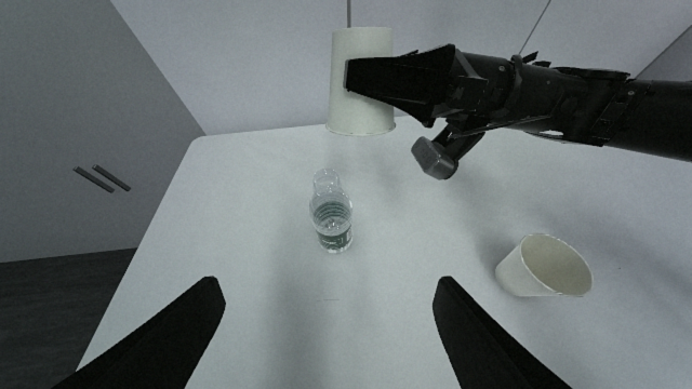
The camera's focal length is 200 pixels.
Of the clear water bottle located at (329, 190) and the white paper cup located at (568, 277), the one sitting further away is the white paper cup.
In this image, the depth of the surface at (447, 19) is roughly 419 mm.
The camera is separated from the surface at (360, 160) by 472 mm.
The distance of the white paper cup located at (568, 277) from the clear water bottle located at (329, 190) is about 327 mm.
The camera is separated from the surface at (357, 153) by 485 mm.
